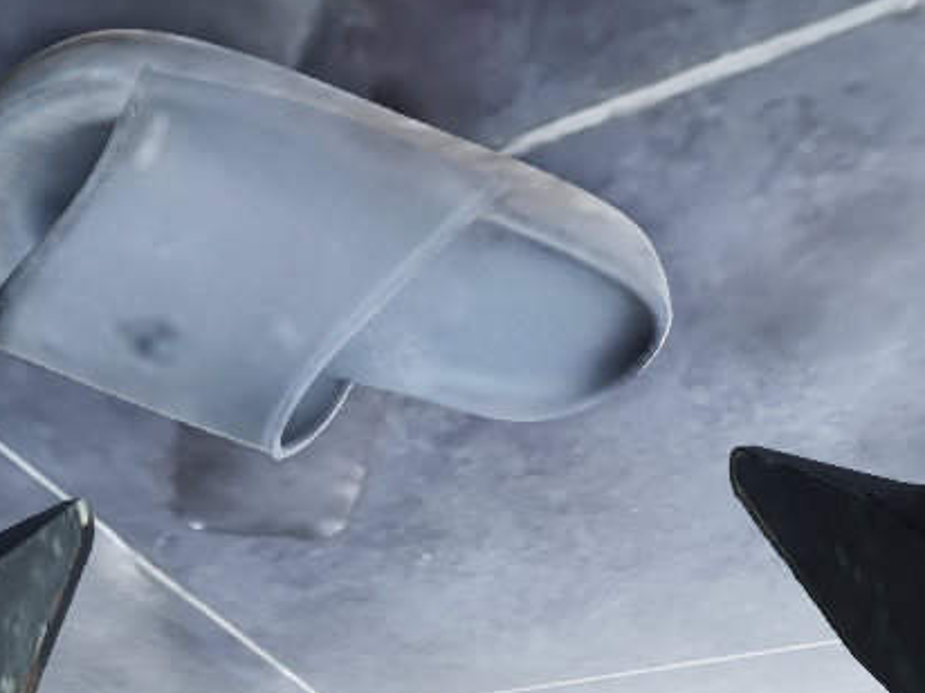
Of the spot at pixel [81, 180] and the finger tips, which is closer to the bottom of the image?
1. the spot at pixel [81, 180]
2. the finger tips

2

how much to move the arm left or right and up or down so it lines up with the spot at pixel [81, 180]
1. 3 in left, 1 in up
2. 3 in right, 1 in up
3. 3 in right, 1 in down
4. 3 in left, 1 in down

1

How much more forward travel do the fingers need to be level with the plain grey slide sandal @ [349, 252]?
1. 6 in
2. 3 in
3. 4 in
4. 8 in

3

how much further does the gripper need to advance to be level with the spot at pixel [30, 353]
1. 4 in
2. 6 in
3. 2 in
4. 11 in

1

